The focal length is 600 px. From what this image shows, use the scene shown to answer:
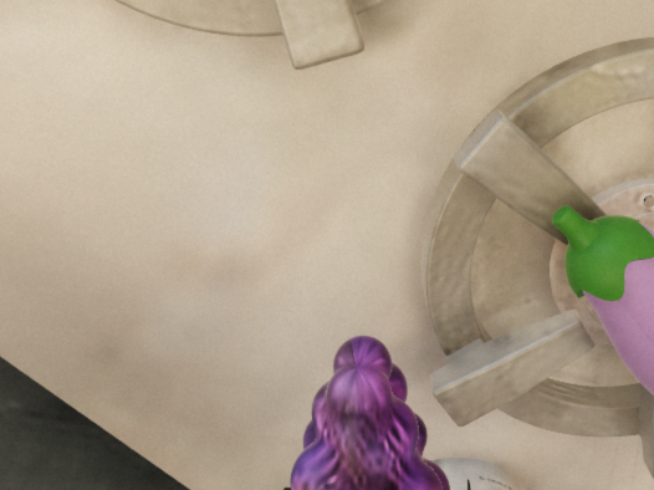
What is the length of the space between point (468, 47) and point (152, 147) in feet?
0.294

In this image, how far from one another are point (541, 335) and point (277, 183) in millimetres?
86

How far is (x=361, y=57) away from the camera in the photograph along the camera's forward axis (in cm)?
15.5

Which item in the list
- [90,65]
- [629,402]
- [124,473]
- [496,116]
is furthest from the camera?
[124,473]

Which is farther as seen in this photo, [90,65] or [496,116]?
[90,65]

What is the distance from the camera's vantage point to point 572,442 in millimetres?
212

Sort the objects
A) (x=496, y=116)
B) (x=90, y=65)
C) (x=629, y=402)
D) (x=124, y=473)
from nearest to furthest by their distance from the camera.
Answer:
1. (x=496, y=116)
2. (x=90, y=65)
3. (x=629, y=402)
4. (x=124, y=473)

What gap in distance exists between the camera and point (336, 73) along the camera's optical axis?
0.157 meters

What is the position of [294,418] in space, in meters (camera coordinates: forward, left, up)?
(0.213, 0.010, -0.059)

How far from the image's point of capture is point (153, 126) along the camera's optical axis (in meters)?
0.168

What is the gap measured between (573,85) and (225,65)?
0.090m

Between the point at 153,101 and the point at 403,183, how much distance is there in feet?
0.232

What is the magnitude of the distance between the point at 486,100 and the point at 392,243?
0.165 feet

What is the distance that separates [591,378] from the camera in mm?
197

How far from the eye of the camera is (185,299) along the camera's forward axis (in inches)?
7.59

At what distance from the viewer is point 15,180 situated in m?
0.178

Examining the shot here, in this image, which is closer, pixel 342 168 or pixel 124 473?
pixel 342 168

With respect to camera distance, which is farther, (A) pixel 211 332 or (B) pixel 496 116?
(A) pixel 211 332

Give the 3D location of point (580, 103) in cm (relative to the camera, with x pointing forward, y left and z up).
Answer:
(14.5, -6.5, 3.6)

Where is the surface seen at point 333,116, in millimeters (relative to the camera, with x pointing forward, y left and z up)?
(163, -3, 35)

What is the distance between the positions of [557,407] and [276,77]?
5.34 inches

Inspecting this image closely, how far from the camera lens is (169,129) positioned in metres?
0.168

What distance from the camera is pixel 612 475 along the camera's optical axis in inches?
8.62
